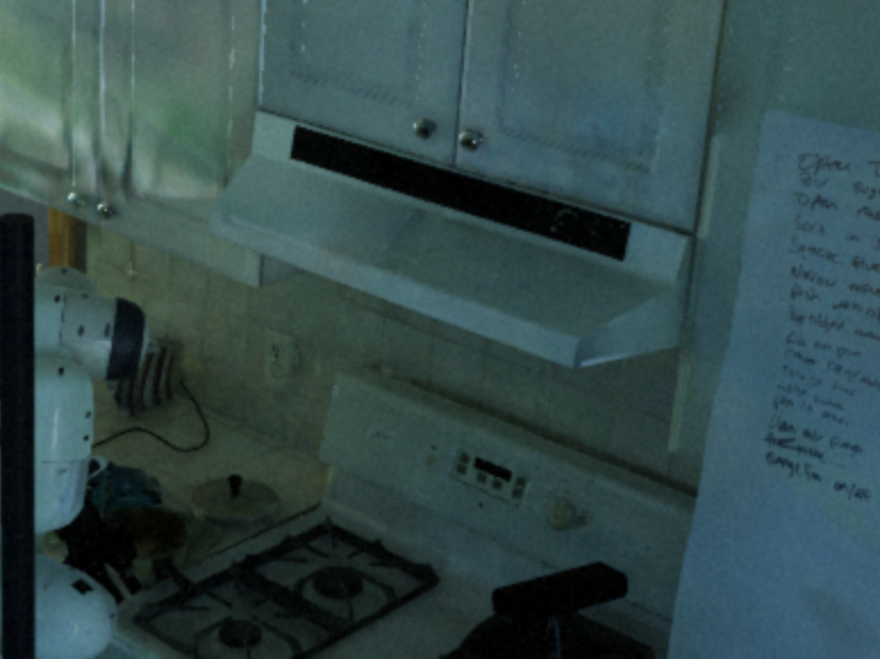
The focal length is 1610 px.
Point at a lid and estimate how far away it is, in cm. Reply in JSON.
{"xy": [226, 510], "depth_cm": 277.7}
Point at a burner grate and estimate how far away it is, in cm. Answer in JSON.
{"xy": [271, 591], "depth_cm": 258.5}
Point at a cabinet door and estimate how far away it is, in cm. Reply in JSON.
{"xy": [57, 101], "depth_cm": 281.4}
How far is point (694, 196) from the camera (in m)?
1.983
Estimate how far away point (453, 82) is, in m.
2.195
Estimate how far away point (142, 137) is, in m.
2.682
